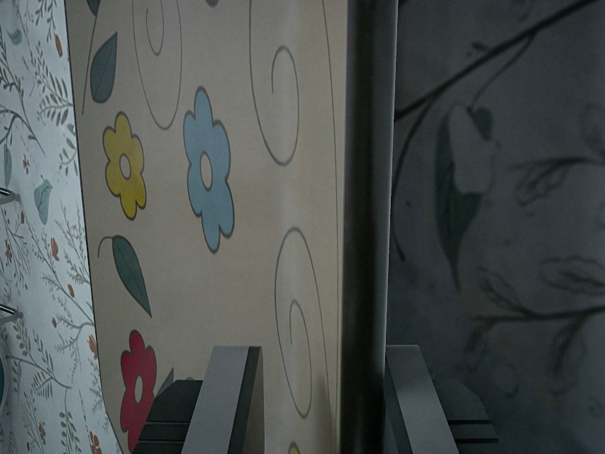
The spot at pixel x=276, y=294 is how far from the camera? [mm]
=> 143 millimeters or so.
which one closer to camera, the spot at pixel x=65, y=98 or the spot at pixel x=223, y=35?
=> The spot at pixel x=223, y=35 sits closer.
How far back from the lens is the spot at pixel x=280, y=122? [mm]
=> Maybe 129 millimeters.
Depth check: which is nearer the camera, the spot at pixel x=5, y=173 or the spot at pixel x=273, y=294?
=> The spot at pixel x=273, y=294 is closest.
